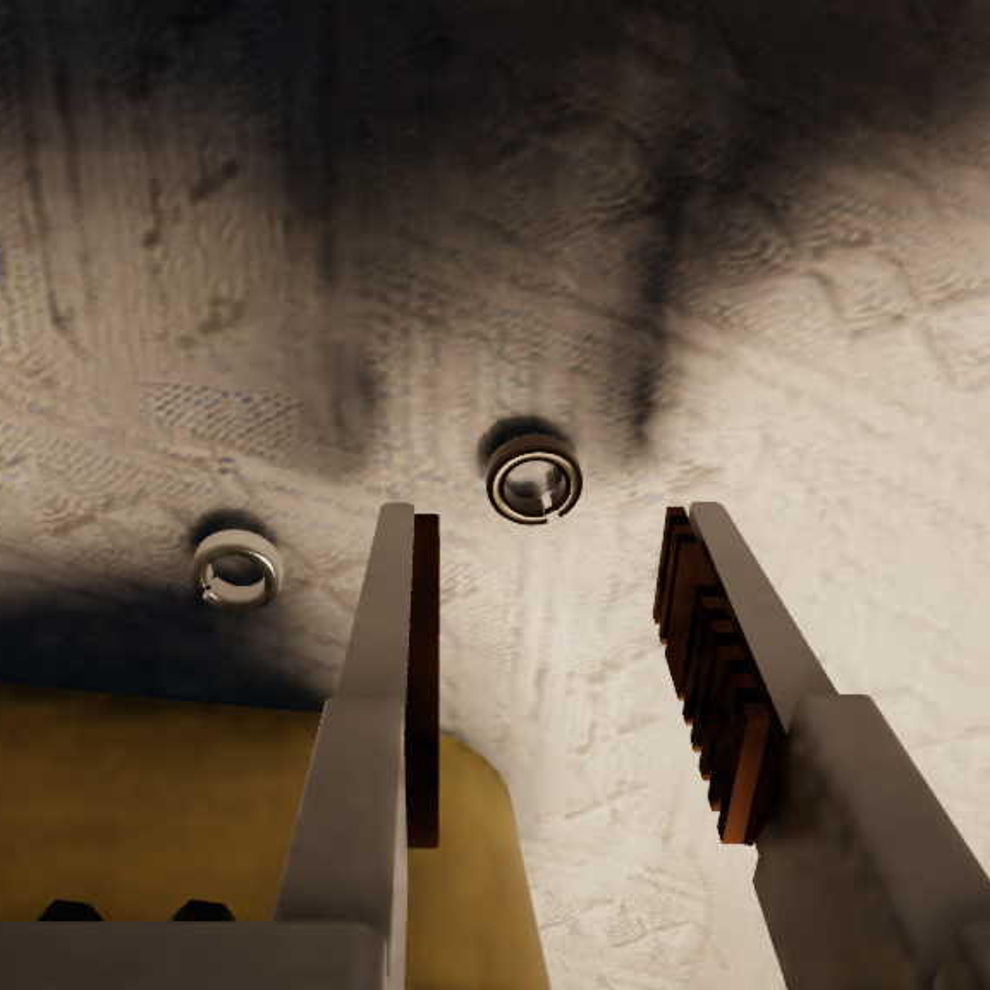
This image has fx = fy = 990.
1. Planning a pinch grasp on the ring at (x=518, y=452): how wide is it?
1.3 centimetres
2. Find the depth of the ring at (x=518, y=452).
13.1 centimetres
